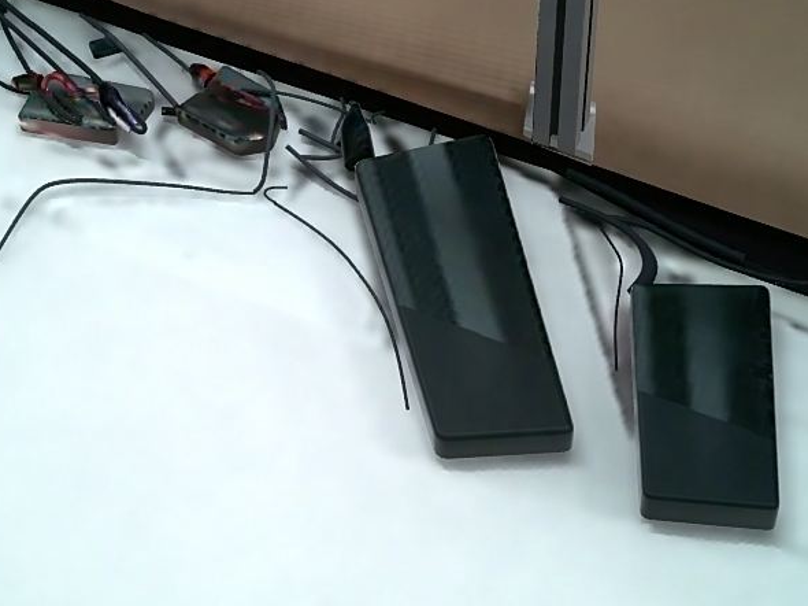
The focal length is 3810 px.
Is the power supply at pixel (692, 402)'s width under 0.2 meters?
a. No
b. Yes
b.
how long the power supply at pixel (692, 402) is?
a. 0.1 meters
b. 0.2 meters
b.
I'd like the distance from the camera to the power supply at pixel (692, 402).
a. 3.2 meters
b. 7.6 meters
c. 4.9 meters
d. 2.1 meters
a.
